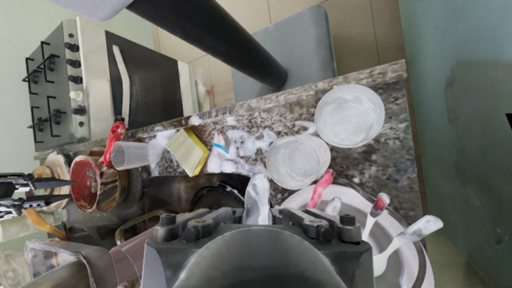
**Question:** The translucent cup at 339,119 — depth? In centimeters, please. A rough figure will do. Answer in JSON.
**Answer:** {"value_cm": 27}

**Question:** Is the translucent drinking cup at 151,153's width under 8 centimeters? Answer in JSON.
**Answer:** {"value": true}

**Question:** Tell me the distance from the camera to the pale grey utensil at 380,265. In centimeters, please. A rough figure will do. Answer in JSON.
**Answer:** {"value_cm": 27}

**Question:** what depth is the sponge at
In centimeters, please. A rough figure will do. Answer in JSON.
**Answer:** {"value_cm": 43}

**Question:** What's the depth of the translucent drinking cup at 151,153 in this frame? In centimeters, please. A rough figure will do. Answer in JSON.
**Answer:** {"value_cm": 49}

